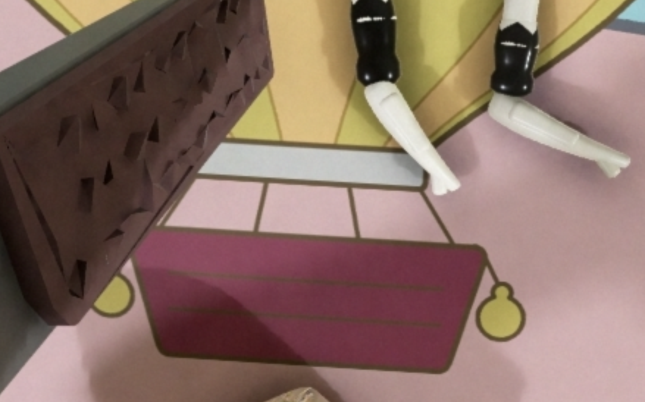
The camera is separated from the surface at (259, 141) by 17 cm.
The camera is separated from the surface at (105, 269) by 7 cm.
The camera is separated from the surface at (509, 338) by 16 cm.
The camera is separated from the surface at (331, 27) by 15 cm.
